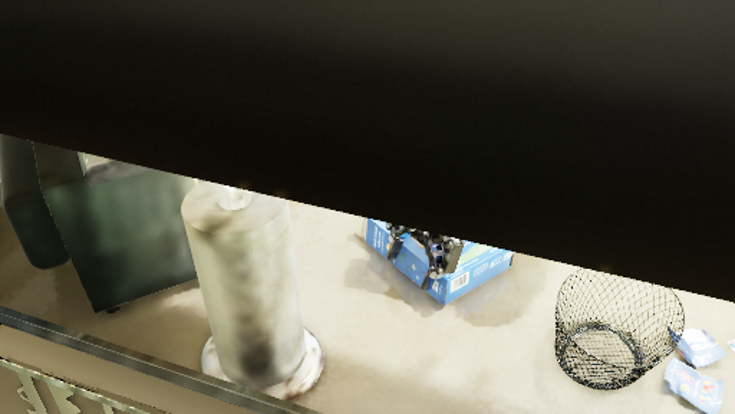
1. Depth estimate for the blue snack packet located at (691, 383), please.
~0.919 m
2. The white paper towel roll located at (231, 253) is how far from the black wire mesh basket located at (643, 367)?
~0.551 m
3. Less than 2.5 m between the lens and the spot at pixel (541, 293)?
yes
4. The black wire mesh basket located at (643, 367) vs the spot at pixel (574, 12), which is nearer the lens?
the spot at pixel (574, 12)
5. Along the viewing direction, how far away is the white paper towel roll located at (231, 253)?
~0.753 m
